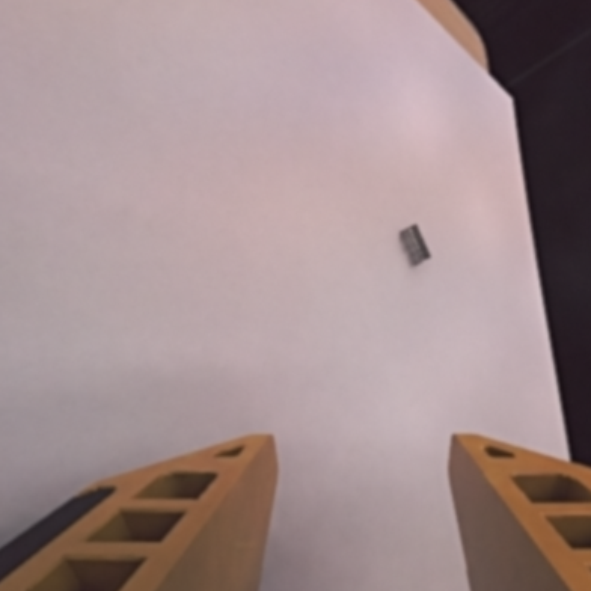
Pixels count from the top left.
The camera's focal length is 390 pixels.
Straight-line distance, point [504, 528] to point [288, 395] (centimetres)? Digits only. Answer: 11.8
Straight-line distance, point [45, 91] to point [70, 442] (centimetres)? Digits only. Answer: 11.5
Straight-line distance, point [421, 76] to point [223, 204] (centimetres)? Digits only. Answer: 22.7
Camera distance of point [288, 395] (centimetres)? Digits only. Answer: 16.8
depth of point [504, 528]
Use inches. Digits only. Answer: 2.2
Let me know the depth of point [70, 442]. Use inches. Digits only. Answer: 4.9
